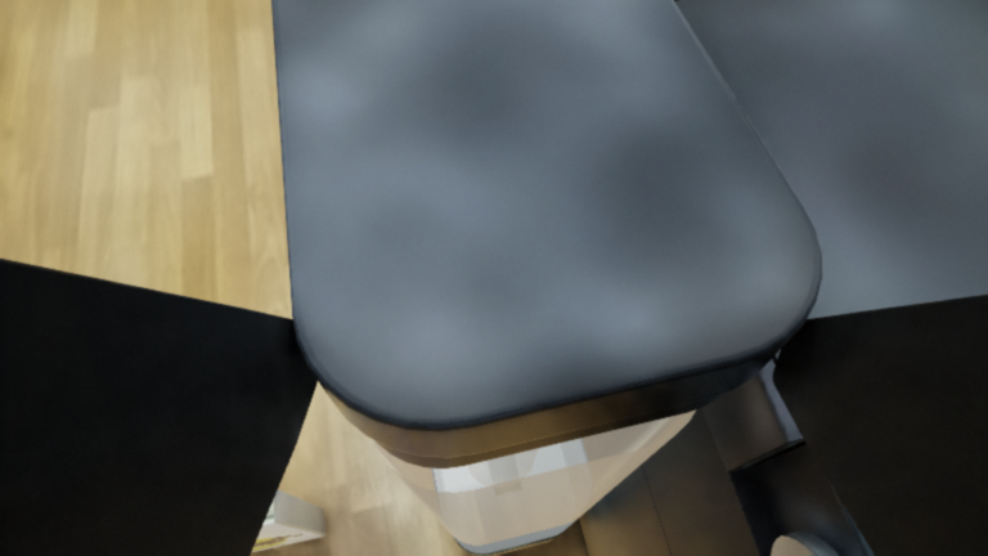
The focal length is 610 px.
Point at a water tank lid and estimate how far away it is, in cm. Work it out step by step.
Pixel: (448, 179)
Edges: (287, 239), (802, 204)
Size in pixels = sqrt((802 - 287)^2 + (239 - 204)^2) = 516 px
Physical size: about 7.9 cm
Distance from the camera = focal length * physical size / size in pixels = 610 * 7.9 / 516 = 9.3 cm
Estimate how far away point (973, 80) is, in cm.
15.7
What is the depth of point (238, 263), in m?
0.485
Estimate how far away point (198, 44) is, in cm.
59.4
